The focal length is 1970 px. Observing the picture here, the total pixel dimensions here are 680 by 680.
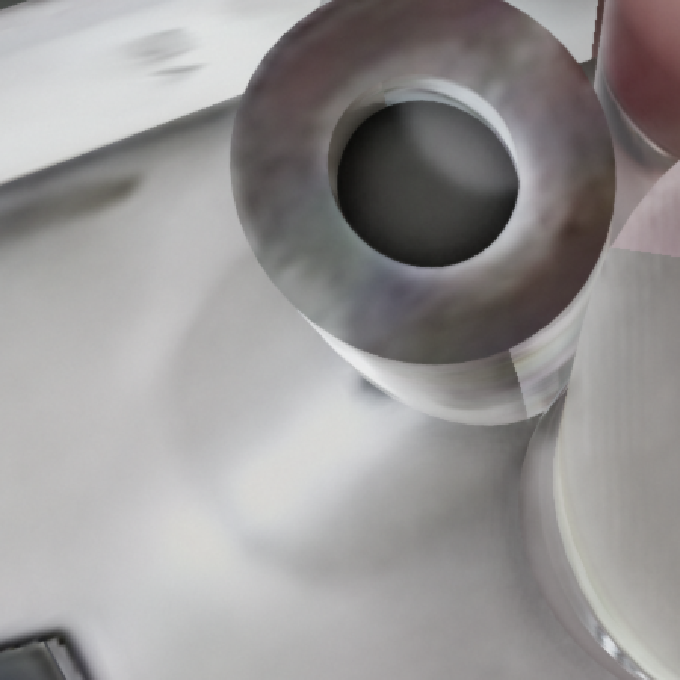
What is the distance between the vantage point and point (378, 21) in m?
0.242

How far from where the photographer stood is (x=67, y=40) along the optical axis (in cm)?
26.2

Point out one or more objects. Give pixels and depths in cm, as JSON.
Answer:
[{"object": "silver cylinder", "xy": [399, 139], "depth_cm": 25.4}]

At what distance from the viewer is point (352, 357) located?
0.254 m

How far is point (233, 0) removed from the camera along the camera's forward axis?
0.269 metres

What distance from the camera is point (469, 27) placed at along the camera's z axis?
0.790 ft

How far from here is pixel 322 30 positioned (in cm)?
24.2

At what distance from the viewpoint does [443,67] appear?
24.0 cm

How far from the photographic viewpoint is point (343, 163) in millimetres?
253
